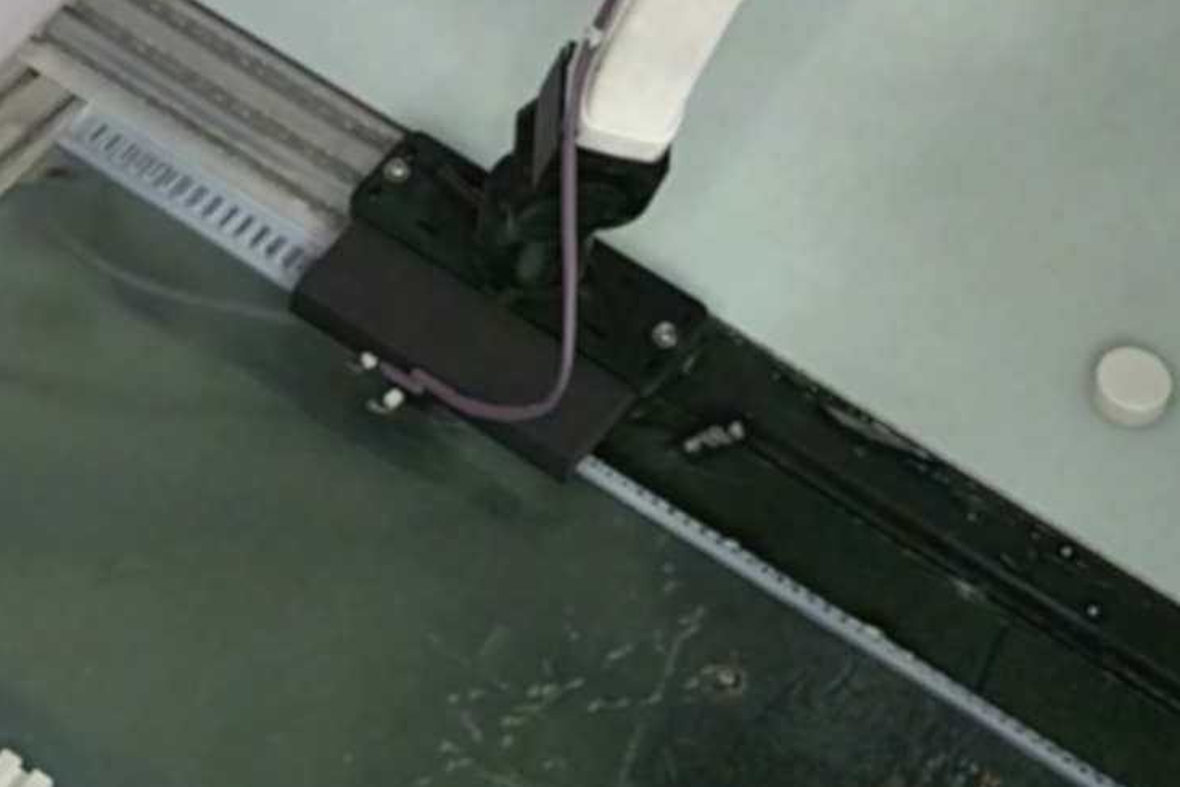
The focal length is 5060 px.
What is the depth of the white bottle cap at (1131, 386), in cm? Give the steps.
Real size ≈ 4.2 cm
Endpoints: (1096, 369), (1165, 403)
Size in pixels = √((1165 - 1096)² + (403 - 369)²) = 77 px
Distance from the camera = focal length · real size / size in pixels = 5060 · 4.2 / 77 = 276.0 cm
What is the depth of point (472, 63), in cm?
287.7
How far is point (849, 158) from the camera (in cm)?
287.5
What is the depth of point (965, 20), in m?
2.952
